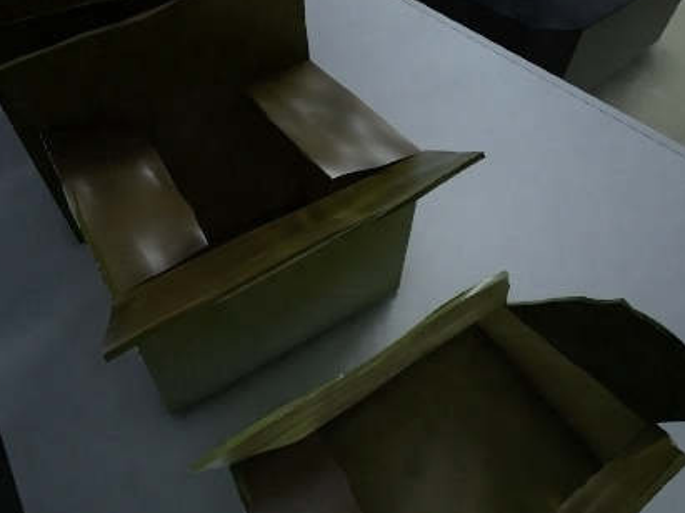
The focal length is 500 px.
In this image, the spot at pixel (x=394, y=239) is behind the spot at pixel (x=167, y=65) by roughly 6 centimetres.
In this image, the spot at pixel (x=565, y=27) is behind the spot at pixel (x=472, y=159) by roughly 68 centimetres.
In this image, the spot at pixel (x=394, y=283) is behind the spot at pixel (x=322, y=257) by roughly 8 centimetres.
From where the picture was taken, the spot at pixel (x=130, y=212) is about 20 centimetres away.
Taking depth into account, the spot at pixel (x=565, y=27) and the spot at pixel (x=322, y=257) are 84 centimetres apart.
